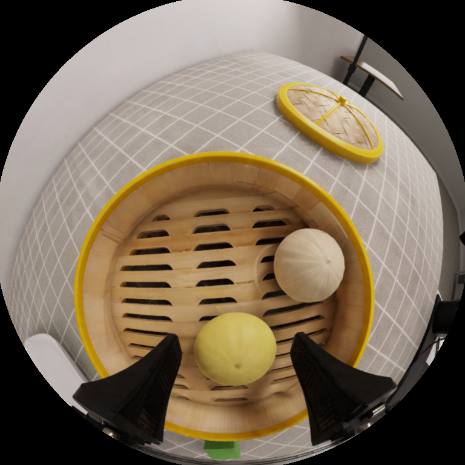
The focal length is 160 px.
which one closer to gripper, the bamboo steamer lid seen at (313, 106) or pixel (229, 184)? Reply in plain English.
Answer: Nearer: pixel (229, 184)
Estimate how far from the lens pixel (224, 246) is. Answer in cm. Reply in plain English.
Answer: Around 15.0 cm.
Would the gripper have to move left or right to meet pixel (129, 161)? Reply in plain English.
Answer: Pretty sure it's left.
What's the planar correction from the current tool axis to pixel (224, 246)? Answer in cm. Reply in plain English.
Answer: In gripper coordinates, pointing the fingers straight at pixel (224, 246) calls for a shift of 1.0 cm left and 5.1 cm up.
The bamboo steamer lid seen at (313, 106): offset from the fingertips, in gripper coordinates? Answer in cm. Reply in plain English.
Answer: Move the gripper 12.2 cm right, 25.2 cm up and 12.4 cm forward.
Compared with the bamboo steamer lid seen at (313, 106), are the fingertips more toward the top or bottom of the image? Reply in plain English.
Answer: The fingertips are closer to the bottom edge than the bamboo steamer lid seen at (313, 106).
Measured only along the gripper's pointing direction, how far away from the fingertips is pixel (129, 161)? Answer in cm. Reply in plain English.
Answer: Roughly 11.4 cm ahead of the tips.
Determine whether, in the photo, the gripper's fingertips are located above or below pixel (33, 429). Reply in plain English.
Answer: In the photo, the gripper's fingertips are above pixel (33, 429).
